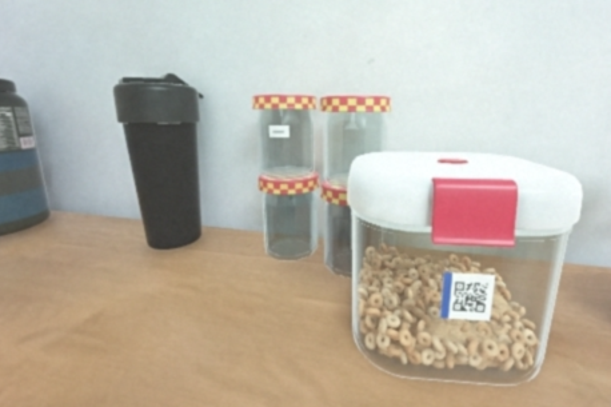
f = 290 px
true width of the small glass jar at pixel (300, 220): 6.6 cm
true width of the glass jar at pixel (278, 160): 6.5 cm
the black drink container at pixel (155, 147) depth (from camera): 35.3 cm
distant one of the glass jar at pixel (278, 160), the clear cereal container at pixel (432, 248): The glass jar
